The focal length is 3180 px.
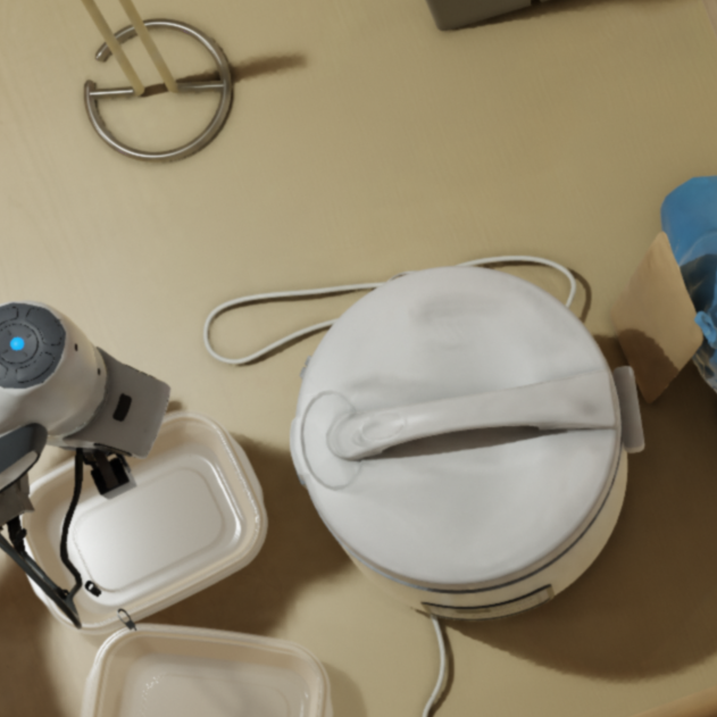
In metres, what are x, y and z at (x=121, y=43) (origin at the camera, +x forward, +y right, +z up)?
(2.905, -0.217, 0.288)

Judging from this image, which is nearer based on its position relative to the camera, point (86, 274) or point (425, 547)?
point (425, 547)

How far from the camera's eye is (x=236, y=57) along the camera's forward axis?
9.484 feet

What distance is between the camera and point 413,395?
2570 mm

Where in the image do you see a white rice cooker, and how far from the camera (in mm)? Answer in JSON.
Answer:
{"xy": [484, 511], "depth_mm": 2541}

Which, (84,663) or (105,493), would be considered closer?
(105,493)

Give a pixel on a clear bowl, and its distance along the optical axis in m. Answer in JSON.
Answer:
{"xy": [165, 688], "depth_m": 2.761}

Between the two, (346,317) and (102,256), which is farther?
(102,256)

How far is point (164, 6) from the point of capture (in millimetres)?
2909

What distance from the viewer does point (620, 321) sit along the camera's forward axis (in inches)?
108.69

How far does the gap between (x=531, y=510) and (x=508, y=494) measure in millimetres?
23

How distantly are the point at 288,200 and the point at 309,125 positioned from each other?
72mm

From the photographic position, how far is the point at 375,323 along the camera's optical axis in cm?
257.9

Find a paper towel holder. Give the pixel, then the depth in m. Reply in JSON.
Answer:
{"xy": [167, 24], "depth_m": 2.894}

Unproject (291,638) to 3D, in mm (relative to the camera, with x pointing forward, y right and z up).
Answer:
(2774, -59, -244)

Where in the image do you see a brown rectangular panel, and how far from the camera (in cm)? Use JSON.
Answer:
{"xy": [652, 323], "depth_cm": 268.1}

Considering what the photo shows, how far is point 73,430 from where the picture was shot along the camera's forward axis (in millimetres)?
2494

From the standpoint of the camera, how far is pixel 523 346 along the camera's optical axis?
8.407ft

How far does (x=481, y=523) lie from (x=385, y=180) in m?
0.434

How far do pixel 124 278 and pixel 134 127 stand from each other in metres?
0.141

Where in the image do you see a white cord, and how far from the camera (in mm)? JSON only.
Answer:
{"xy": [340, 289], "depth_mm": 2823}

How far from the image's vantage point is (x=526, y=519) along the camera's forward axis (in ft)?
8.310
